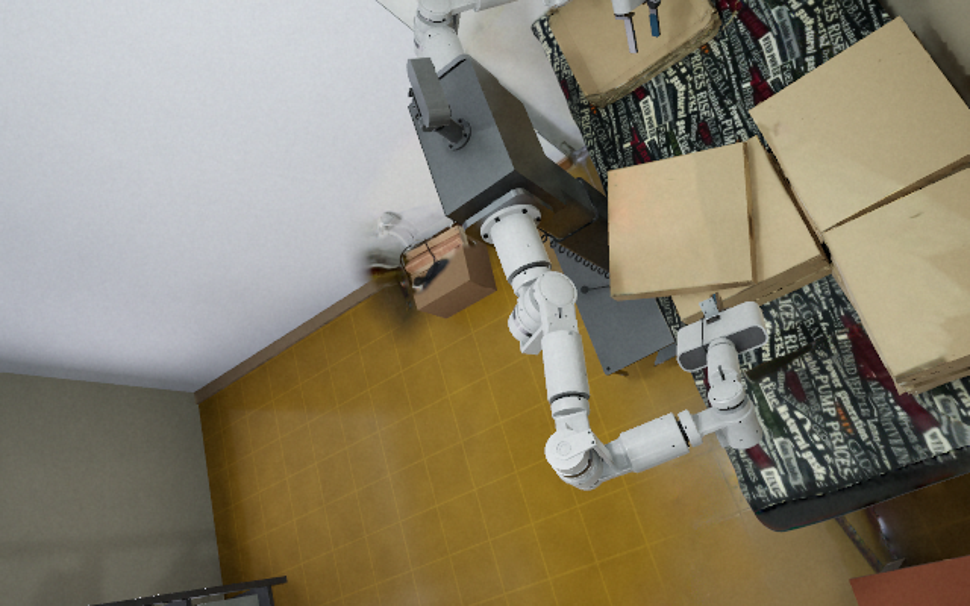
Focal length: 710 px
Quick check: width of the brown pizza box at <672, 235> in metres?

0.32 metres.

How far from the camera would you say the flat tan cardboard at <704, 31> is in metres?

1.84 metres.

Give me the depth of the brown pizza box at <672, 235>. (Unit: metres)

1.61 metres.

